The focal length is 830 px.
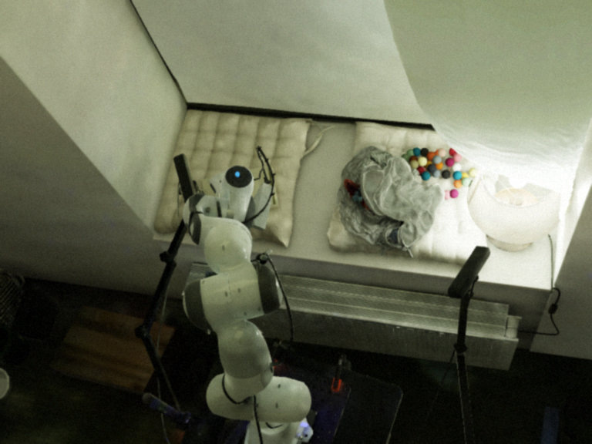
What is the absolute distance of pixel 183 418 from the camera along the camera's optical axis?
7.436 ft

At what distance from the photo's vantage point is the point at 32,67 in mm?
1854

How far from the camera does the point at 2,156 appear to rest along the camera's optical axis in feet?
7.414

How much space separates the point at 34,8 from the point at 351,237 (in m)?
1.106

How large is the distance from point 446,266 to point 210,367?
3.887ft

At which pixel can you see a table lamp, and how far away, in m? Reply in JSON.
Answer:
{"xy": [499, 214], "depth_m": 2.150}

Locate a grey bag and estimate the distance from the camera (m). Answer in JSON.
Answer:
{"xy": [396, 193], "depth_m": 2.400}

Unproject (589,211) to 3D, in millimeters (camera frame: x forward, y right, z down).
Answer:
(1885, 670, -24)

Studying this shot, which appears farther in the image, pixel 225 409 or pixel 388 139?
pixel 388 139

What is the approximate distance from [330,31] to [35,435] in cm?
202.1

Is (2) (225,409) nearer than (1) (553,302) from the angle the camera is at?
Yes

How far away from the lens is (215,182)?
2286mm

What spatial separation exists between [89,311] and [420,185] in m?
1.485

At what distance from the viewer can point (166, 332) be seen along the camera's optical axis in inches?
123.24

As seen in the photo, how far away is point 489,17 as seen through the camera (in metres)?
1.496

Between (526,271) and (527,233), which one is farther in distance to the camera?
(526,271)

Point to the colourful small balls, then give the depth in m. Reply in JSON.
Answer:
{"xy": [435, 173], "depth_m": 2.459}

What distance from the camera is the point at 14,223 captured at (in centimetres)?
281.8

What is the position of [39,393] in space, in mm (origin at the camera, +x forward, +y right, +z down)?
(3290, -1022, 684)

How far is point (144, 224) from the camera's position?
2.568 metres
